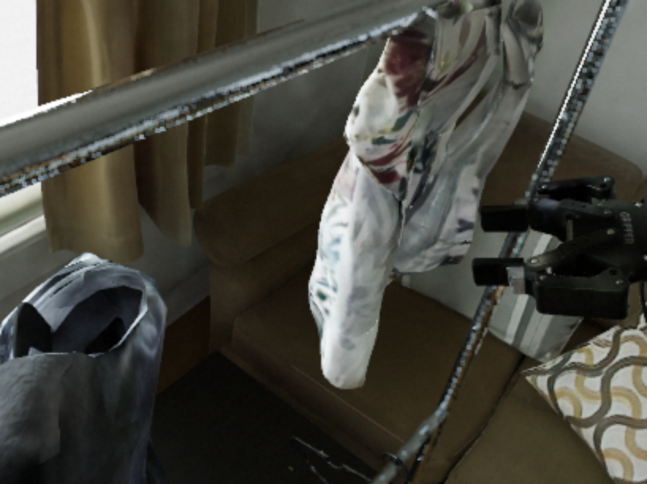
The distance between the camera and the white patterned garment at (x=438, y=187) comes out to 49.6 centimetres.
Between the clothes rack at (x=56, y=132) and the surface at (x=570, y=294), the one that lies farther from the camera is the surface at (x=570, y=294).
The depth offset of the surface at (x=620, y=89) relative to the surface at (x=571, y=222) is 152.4 centimetres.
In camera coordinates, the surface at (x=16, y=456) has a depth of 22.1 centimetres.
Measured from the camera, the surface at (x=255, y=147) is 218.8 centimetres away.
